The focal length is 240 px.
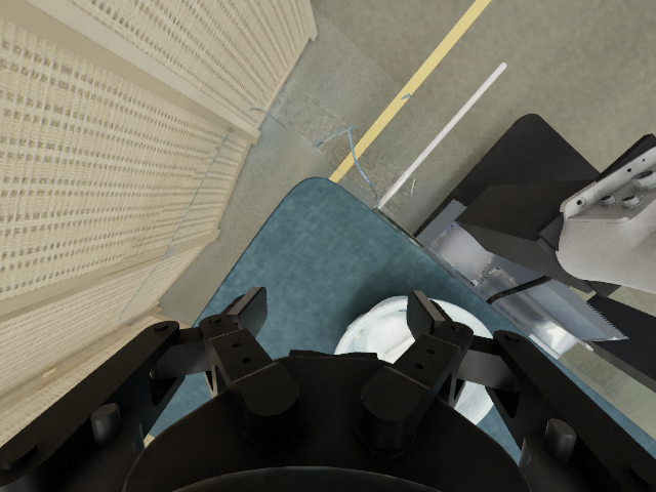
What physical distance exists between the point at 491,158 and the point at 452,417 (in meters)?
1.067

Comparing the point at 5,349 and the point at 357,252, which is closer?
the point at 357,252

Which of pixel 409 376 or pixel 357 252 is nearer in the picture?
pixel 409 376

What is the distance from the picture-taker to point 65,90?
0.428 meters

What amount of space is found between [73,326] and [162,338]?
3.437 ft

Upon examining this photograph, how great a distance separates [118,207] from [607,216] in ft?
3.208

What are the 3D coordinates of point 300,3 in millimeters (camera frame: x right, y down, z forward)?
(-86, -821, 820)

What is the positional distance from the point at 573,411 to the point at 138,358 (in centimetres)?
12.5

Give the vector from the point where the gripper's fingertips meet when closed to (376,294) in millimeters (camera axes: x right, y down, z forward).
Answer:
(88, 58, 295)

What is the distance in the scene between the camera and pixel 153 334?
0.093 metres

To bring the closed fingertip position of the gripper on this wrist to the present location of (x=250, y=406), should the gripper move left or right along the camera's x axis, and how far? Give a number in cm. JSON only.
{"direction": "left", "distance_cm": 2.3}

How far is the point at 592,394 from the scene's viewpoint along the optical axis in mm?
443

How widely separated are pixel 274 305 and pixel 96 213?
0.495 meters

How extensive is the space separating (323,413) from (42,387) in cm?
132.5

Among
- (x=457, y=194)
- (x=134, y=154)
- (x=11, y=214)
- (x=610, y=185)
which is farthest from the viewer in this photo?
(x=457, y=194)

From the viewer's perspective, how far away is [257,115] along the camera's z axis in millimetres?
1021

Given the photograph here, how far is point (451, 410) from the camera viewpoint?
61 mm

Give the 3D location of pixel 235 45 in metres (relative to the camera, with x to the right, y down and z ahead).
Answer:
(-0.258, -0.568, 0.694)

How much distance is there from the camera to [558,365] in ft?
1.439

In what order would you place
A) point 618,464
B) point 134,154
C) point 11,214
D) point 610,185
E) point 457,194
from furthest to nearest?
point 457,194 → point 134,154 → point 11,214 → point 610,185 → point 618,464

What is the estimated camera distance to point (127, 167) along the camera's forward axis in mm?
606

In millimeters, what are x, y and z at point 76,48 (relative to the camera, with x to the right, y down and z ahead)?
(-410, -324, 413)

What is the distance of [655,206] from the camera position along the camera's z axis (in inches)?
11.40

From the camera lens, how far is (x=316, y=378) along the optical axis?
0.236ft

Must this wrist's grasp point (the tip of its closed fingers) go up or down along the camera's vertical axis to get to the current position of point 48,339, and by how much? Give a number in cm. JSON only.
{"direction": "down", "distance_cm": 24.3}

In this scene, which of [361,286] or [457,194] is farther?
[457,194]

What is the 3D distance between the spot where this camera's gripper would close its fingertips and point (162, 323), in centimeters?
8.9
